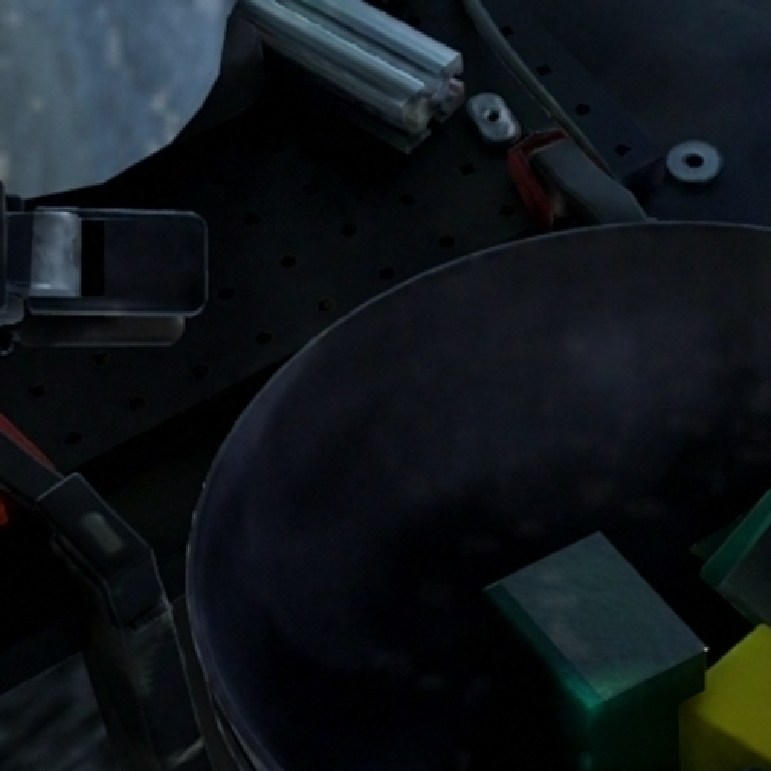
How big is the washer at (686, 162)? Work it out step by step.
Physical size ≈ 2.1 cm
Opposite edges: (665, 162), (723, 162)
Apparent size = 723 − 665 = 58 px
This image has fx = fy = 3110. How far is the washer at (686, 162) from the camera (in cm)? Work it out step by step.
Depth = focal length × physical size / apparent size = 3110 × 2.1 / 58 = 112.6 cm
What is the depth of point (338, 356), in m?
0.59
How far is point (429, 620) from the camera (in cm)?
60.9
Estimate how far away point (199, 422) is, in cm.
107.3
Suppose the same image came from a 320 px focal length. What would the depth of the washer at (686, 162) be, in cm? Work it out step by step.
Depth = focal length × physical size / apparent size = 320 × 2.1 / 58 = 11.6 cm
